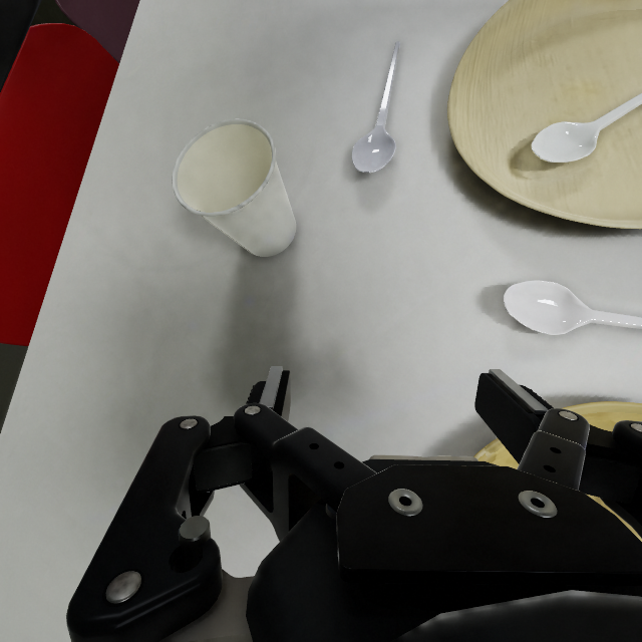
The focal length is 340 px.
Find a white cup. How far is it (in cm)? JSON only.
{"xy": [218, 155], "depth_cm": 26.5}
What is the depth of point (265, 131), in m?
0.233
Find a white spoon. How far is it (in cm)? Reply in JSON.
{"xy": [536, 311], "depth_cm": 24.3}
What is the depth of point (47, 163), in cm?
47.6
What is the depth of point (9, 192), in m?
0.437
